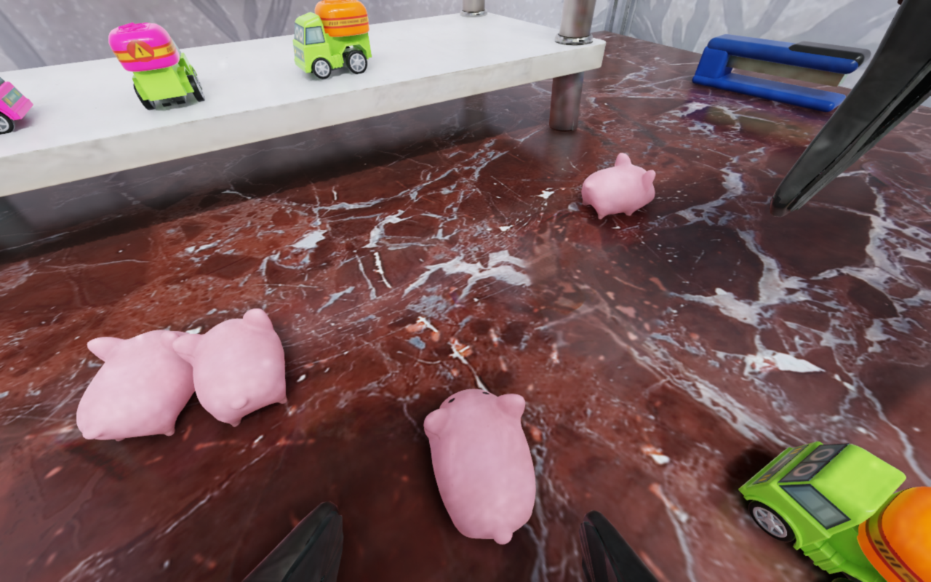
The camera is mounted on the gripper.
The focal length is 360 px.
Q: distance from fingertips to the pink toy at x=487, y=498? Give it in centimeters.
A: About 1.1 cm.
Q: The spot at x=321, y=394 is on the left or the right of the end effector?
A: Left, as far as I can tell.
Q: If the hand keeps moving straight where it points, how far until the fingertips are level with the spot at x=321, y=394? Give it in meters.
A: 0.059 m in the pointing direction.
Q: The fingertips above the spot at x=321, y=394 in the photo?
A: No.
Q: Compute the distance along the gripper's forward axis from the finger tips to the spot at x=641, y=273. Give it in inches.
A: Approximately 4.8 in.
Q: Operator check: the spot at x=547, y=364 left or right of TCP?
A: That's right.
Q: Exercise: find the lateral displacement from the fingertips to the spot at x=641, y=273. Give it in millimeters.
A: Probably 92 mm right.
